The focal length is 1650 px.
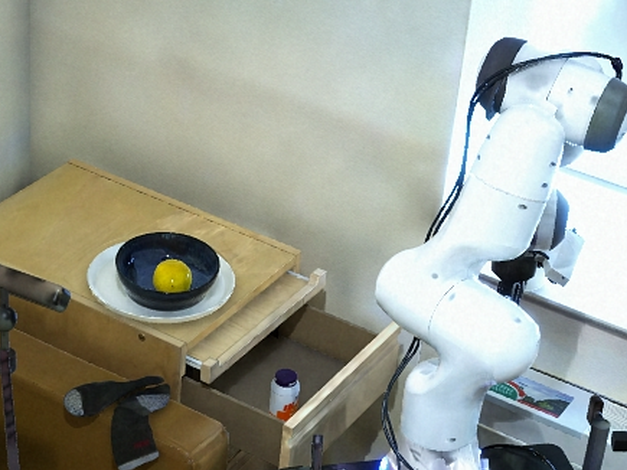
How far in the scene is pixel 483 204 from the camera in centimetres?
214.0

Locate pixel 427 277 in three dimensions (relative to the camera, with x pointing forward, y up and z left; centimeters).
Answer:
(220.0, -5.7, -15.2)

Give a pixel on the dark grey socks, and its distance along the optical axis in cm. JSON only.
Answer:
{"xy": [98, 395], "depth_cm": 270.5}

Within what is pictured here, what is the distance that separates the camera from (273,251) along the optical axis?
3.095 metres

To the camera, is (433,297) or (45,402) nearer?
(433,297)

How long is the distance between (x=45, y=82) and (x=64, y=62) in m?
0.079

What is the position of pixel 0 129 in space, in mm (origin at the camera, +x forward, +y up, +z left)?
(3398, 219, 645)

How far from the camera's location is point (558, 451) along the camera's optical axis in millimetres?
2645

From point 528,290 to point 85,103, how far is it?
101.6 centimetres

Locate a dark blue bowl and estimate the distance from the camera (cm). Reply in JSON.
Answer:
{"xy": [193, 253], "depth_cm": 297.2}

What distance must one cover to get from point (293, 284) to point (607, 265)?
0.585 m

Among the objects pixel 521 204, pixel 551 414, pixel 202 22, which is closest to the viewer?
pixel 521 204

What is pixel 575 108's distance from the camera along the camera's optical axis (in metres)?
2.166

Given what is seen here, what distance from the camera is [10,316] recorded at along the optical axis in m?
2.094

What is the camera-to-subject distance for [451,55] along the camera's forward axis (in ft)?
9.406

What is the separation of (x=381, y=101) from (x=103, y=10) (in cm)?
62.9

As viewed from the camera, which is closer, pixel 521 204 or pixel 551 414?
pixel 521 204

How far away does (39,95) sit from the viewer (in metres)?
3.435

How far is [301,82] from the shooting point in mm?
3063
